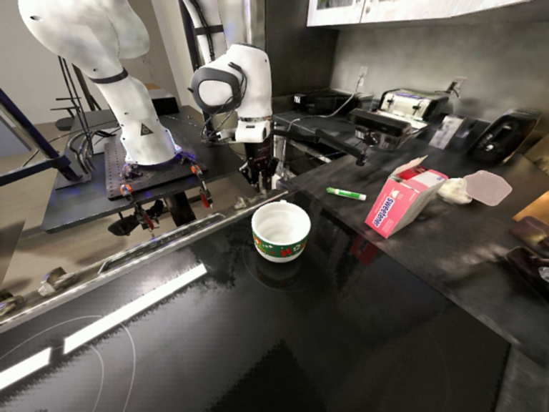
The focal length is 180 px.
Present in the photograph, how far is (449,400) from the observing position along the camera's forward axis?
0.800 feet

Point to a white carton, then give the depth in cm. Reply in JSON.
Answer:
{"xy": [437, 141], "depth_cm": 88.3}

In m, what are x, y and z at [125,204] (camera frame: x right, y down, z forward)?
(-0.438, -0.003, 0.520)

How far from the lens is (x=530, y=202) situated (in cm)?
58.4

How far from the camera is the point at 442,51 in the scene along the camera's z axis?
3.117 feet

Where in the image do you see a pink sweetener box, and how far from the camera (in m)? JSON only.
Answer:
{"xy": [394, 193], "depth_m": 0.397}

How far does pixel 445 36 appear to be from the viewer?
0.921m

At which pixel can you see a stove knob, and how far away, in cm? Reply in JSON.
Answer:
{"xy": [51, 284], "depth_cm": 33.9}

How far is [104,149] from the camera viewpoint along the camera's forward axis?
2.436 feet

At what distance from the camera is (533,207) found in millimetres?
485

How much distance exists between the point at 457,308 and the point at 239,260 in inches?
17.02

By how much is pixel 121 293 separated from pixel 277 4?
1411 mm

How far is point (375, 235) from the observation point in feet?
1.523

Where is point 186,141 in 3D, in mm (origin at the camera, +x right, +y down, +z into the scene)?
(-423, -309, 854)

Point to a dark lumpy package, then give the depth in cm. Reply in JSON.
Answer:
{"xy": [531, 267], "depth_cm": 36.3}

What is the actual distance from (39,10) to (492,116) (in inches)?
65.15

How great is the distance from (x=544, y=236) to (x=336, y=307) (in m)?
0.539

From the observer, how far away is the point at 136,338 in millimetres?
287

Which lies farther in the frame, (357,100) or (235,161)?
(357,100)

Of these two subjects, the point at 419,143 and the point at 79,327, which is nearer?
the point at 79,327

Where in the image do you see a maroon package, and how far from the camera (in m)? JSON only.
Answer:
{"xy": [523, 230], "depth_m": 0.445}
